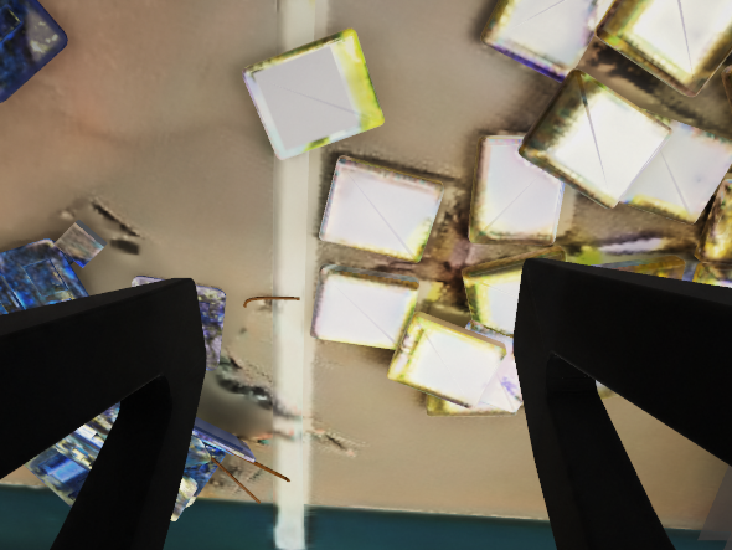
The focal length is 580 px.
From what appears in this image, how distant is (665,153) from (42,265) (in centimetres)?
18.7

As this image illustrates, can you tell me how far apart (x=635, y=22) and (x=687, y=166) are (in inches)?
1.79

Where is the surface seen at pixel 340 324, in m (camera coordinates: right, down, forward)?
(-0.008, 0.016, 0.189)

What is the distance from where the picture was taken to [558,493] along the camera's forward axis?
6.3cm

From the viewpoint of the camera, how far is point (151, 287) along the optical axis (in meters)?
0.07

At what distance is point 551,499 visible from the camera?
0.215 ft

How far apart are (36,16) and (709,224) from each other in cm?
19.9

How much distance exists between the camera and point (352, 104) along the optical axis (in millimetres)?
157

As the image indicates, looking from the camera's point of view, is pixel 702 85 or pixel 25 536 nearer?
pixel 702 85

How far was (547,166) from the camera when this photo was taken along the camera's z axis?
16.0cm

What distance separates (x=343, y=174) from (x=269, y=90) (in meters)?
0.03

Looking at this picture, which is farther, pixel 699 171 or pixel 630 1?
pixel 699 171

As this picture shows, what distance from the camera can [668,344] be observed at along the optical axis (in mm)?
41

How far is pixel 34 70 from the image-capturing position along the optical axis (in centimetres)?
15.6

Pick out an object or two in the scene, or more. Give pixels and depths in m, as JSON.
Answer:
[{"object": "white rectangular block", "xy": [348, 299], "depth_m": 0.185}]

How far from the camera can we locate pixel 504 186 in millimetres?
168

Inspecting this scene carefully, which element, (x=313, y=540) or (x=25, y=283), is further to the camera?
(x=313, y=540)

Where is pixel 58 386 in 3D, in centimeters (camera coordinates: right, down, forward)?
(-2.4, 0.9, 4.6)
